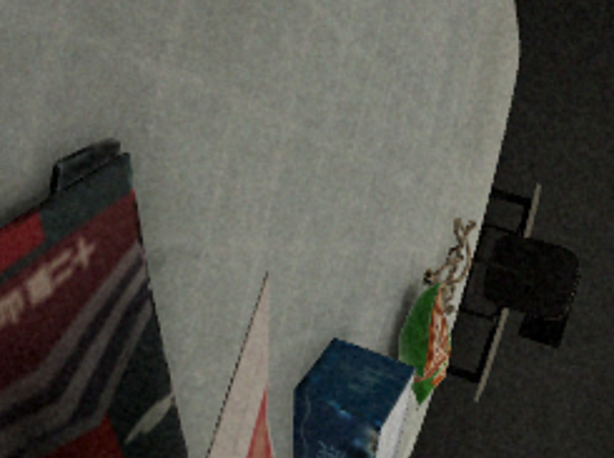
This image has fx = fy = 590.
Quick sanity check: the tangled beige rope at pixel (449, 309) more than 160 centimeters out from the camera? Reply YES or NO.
NO

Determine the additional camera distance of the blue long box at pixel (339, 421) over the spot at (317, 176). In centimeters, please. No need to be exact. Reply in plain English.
The blue long box at pixel (339, 421) is farther by 4 centimeters.

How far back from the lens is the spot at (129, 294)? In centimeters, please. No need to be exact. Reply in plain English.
Somewhere near 15 centimeters.

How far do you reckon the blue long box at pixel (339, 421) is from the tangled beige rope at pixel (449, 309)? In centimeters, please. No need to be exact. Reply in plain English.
It comes to 48 centimeters.

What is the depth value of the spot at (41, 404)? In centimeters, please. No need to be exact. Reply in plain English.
Maybe 12 centimeters.

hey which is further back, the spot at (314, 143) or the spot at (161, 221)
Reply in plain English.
The spot at (314, 143), by depth.

